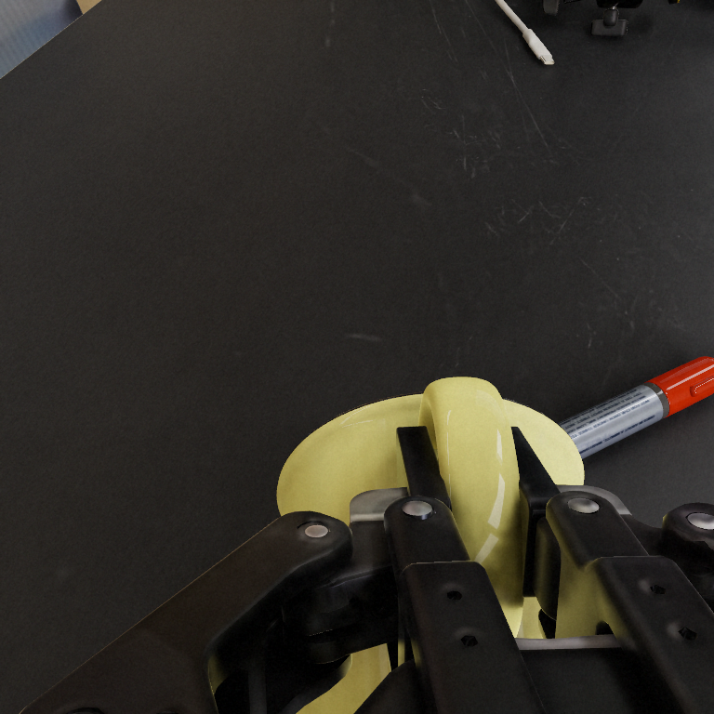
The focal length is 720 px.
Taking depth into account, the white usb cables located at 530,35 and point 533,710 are 50 cm apart.
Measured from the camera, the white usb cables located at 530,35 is 49 cm away.
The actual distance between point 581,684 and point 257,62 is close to 47 cm.
